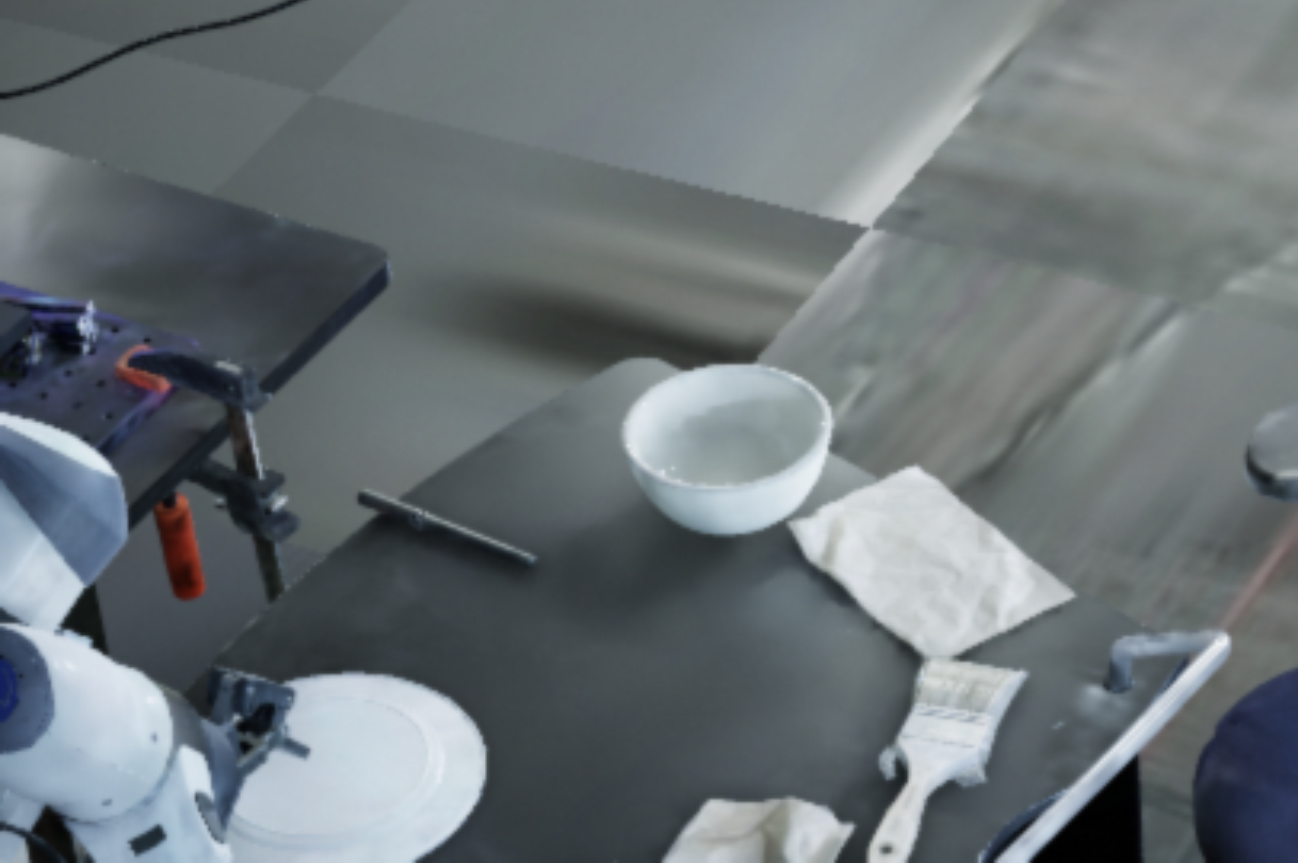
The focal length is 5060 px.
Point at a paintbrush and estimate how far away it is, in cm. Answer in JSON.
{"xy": [947, 749], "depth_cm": 297.4}
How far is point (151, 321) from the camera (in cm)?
326.6
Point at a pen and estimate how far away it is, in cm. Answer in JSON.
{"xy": [493, 544], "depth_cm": 316.7}
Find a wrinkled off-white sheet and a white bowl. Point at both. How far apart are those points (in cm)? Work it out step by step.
Wrinkled off-white sheet: at (909, 522), depth ~ 316.2 cm
White bowl: at (720, 481), depth ~ 320.6 cm
Offset across the image ~ 12.1 cm
Depth offset = 320.6 - 316.2 = 4.4 cm
Straight-line distance = sqrt(offset across the image**2 + depth offset**2) = sqrt(12.1**2 + 4.4**2) = 12.9 cm
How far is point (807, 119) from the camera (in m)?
4.83
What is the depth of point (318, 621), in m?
3.13
